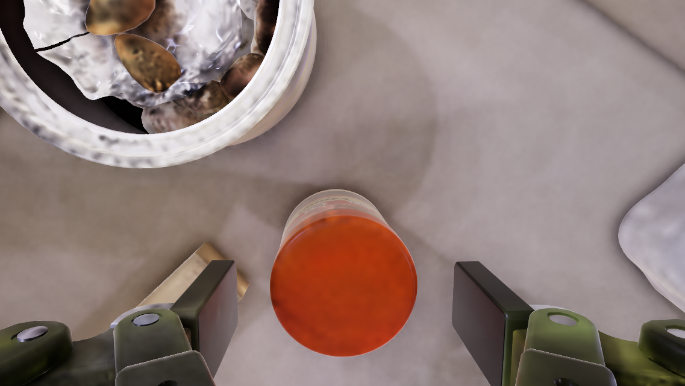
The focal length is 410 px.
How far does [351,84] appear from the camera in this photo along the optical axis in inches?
6.25

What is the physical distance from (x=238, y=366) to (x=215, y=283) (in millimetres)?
92

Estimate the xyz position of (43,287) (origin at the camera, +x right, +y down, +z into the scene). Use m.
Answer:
(-0.126, 0.040, 0.168)

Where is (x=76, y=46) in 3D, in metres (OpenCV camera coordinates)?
(-0.076, -0.042, 0.114)

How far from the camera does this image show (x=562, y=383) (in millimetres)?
55

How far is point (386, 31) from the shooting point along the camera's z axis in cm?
15.6

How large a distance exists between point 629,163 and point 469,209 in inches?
2.58

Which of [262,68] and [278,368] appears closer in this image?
[262,68]

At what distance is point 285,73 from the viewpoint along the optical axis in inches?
3.84

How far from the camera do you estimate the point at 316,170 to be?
0.537 feet

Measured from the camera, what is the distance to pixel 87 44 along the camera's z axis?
116mm

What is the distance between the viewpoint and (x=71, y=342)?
0.07m

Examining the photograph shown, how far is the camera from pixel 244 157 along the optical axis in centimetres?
16.2

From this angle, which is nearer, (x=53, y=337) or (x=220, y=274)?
(x=53, y=337)

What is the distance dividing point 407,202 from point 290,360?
85mm

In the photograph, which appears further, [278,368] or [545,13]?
[278,368]

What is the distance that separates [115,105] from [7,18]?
3.7 centimetres
